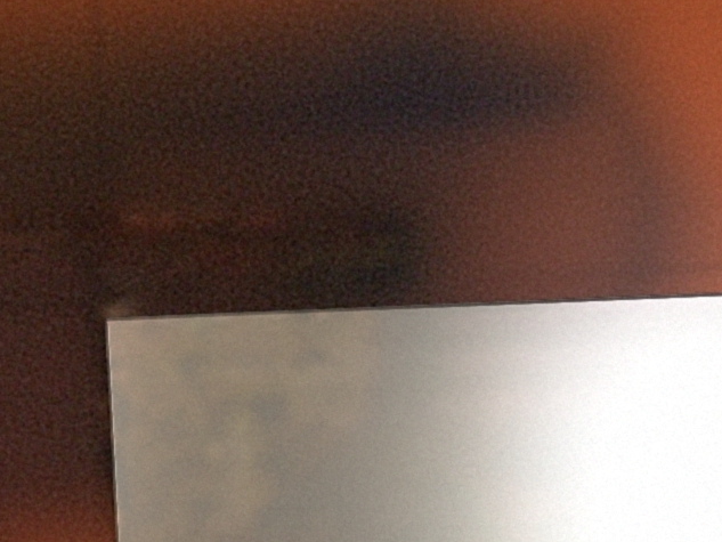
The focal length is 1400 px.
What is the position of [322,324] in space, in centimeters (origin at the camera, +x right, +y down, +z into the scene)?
(-1.6, 2.2, 58.4)

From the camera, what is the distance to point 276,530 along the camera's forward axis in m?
0.577

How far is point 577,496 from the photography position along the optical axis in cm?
58.0

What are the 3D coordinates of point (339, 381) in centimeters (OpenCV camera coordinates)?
(-0.9, 4.6, 58.2)

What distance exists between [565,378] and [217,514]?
155 millimetres

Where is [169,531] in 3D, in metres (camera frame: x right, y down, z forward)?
(-0.079, 0.108, 0.576)

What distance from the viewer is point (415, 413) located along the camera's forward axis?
58.2 centimetres

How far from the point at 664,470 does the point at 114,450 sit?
228 millimetres

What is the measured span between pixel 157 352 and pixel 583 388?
0.584ft

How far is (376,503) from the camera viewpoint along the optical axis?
1.897 feet

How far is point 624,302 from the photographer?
58.7 centimetres

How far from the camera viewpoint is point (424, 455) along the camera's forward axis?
22.84 inches

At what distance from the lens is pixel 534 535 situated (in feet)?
1.896

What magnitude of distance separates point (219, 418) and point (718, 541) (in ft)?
0.698

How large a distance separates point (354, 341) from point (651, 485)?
5.40 inches

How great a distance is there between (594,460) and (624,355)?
4.5 centimetres

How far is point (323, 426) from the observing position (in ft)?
1.905

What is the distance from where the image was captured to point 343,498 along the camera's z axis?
57.8 cm
